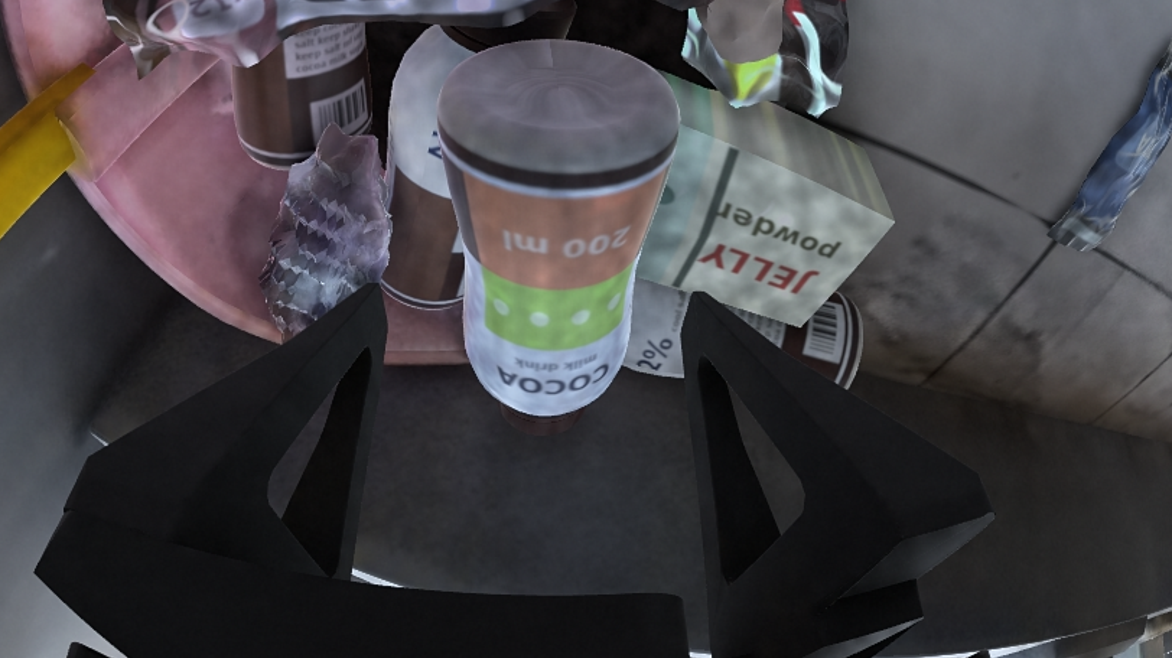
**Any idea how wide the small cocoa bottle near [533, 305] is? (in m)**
Approx. 0.045 metres

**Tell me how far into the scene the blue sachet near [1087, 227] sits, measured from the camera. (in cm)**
Approx. 13.9 centimetres

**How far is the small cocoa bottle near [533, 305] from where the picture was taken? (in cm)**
Approx. 12.9 centimetres

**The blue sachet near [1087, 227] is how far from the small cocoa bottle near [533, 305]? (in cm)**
Approx. 25.2 centimetres

